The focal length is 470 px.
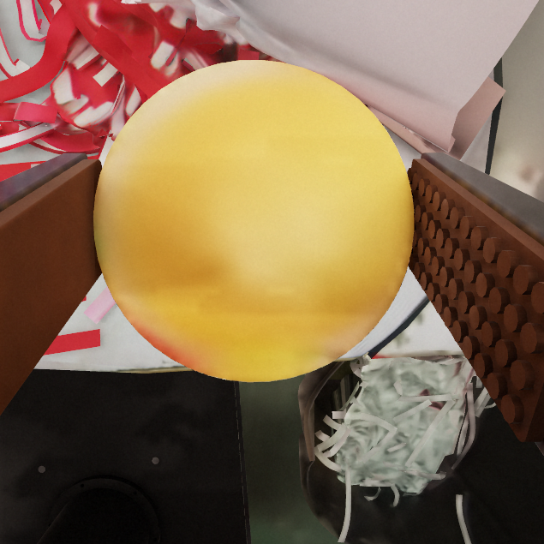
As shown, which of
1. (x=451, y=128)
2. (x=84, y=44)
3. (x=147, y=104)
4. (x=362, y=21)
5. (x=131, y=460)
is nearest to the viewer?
(x=147, y=104)

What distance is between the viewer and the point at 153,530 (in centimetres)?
80.3

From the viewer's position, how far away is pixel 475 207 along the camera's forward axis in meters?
0.063

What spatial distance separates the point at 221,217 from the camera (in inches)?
3.36

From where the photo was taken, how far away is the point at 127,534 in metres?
0.725

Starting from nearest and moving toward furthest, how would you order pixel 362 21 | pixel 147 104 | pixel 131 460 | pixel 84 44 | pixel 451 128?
pixel 147 104 → pixel 362 21 → pixel 451 128 → pixel 84 44 → pixel 131 460

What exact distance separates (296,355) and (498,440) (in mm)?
1010

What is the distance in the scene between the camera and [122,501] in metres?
0.775

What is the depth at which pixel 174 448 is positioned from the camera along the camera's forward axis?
0.805m

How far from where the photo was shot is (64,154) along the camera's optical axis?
89 millimetres

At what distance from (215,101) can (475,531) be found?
0.996 meters

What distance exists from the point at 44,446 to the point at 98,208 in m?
0.858

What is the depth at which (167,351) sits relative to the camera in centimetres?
8.7

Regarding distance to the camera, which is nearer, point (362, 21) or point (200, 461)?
point (362, 21)

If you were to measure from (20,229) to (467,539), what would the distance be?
3.168ft

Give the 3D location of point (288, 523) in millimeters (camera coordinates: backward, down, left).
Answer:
(-1215, 651, -42)

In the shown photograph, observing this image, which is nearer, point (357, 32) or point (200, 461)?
point (357, 32)

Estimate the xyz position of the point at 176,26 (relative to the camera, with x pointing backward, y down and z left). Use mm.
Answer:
(-363, -190, 74)

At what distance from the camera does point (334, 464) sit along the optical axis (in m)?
0.750

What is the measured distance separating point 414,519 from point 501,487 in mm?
173

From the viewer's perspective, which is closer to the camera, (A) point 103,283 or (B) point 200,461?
(A) point 103,283

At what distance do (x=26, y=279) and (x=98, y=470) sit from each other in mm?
860

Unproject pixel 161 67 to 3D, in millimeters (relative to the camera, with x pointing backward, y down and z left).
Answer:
(-380, -166, 90)
